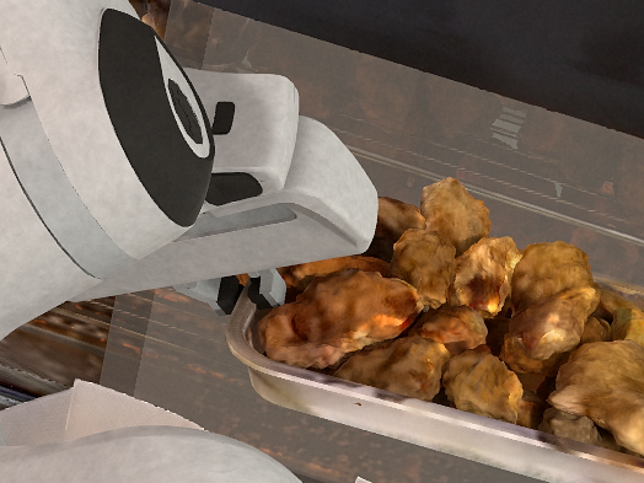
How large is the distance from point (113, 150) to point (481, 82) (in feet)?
1.214

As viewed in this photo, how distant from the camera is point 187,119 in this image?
71.7cm

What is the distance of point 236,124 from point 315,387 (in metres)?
0.162

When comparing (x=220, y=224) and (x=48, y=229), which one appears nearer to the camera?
(x=48, y=229)

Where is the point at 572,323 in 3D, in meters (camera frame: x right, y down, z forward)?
(0.140, 0.046, 0.912)

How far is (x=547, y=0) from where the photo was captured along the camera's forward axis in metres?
0.949

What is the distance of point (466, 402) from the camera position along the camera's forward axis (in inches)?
34.20

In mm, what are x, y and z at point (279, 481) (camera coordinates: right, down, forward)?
(-14, 81, 549)

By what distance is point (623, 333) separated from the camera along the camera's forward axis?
0.947 meters

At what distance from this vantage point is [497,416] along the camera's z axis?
0.867 m

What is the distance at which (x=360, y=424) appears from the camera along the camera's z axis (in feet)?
2.947

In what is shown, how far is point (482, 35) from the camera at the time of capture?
972 mm

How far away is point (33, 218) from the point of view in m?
0.682

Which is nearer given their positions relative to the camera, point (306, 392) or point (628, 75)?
point (306, 392)

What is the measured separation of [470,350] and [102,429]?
1.450 ft

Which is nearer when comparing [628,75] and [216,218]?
[216,218]

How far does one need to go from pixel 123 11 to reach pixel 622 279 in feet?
1.337

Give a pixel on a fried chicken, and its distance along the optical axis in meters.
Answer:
[472, 387], 0.870 meters
